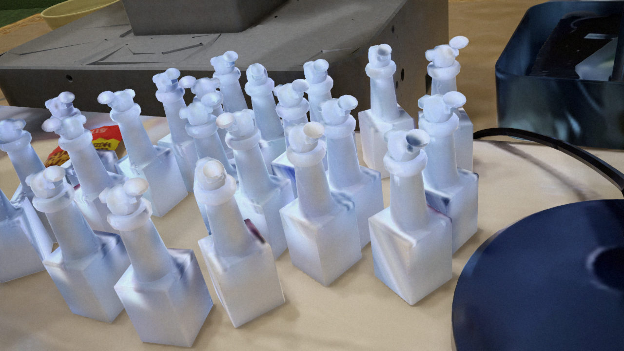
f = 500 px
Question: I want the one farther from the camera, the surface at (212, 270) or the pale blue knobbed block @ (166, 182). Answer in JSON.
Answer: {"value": "pale blue knobbed block @ (166, 182)"}

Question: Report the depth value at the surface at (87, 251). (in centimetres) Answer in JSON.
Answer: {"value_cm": 21.5}

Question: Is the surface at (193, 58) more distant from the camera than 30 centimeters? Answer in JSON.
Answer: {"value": true}

